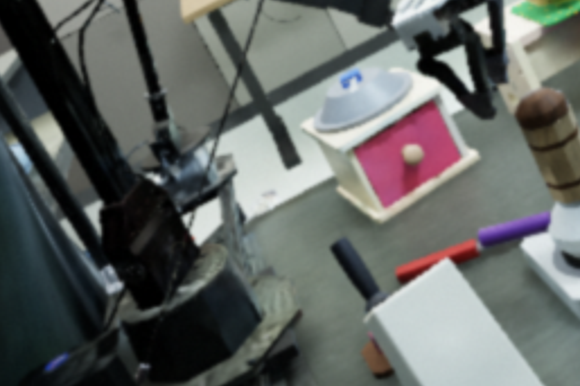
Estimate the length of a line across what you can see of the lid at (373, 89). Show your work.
Physical size ~ 13.2 cm
Opposite edges: (313, 119), (408, 72)
Size in the image = sqrt((408 - 313)**2 + (119 - 72)**2) = 106 px
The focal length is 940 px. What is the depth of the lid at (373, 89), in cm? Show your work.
Depth = focal length * physical size / size in the image = 940 * 13.2 / 106 = 117.1 cm
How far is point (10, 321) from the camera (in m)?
1.02
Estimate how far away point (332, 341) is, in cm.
91.7
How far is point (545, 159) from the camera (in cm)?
77.5
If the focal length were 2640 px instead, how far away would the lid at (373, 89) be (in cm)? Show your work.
Depth = focal length * physical size / size in the image = 2640 * 13.2 / 106 = 328.8 cm
